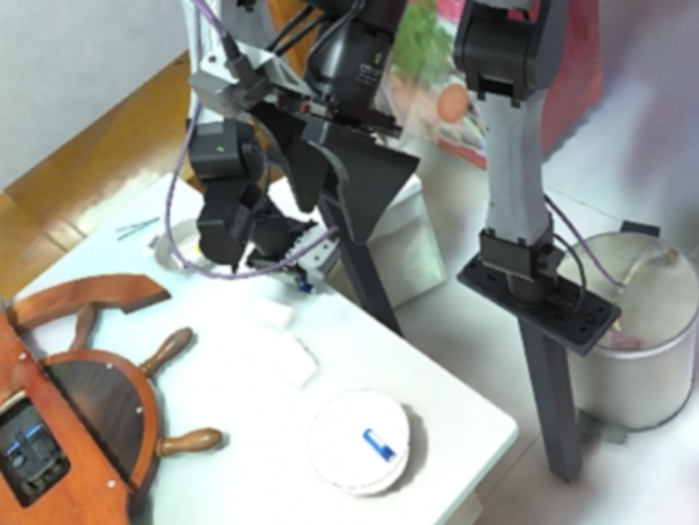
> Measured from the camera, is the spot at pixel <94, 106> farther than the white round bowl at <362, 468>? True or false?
true
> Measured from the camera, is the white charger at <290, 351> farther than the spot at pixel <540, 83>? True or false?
true
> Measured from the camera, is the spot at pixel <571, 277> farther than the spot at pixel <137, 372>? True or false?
true
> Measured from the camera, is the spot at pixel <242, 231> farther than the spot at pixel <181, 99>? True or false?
false
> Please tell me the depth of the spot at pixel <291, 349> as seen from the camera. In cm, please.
Somewhere near 106.3cm.
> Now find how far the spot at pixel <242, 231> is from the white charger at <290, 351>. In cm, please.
It's about 19.7cm.
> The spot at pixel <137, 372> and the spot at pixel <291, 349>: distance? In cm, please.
22.7cm or so.
